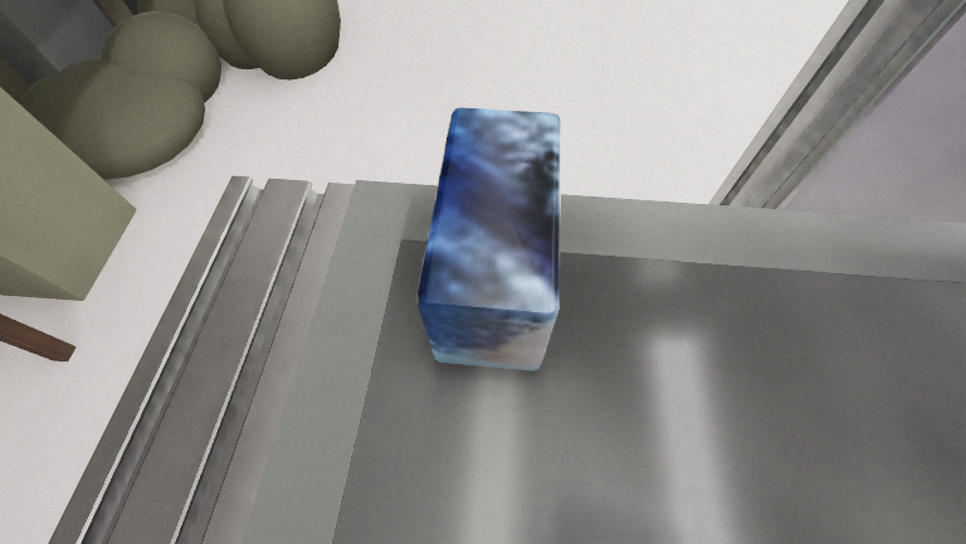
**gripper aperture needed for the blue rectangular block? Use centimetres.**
3.9

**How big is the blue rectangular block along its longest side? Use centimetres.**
9.0

